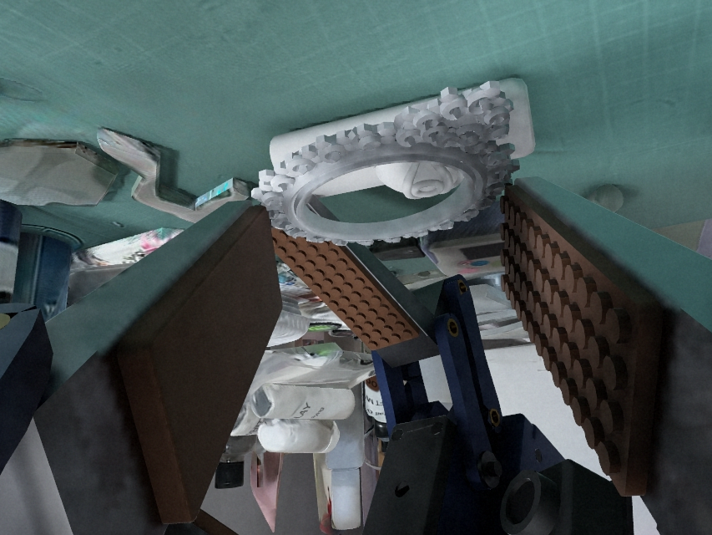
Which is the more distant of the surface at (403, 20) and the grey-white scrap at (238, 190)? The grey-white scrap at (238, 190)
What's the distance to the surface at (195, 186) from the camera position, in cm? 18.3 cm
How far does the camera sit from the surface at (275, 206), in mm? 97 mm
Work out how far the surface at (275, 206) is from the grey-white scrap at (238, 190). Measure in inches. 3.4 in
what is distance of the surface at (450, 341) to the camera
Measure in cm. 17.0 cm
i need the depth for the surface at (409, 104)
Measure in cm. 13.3 cm
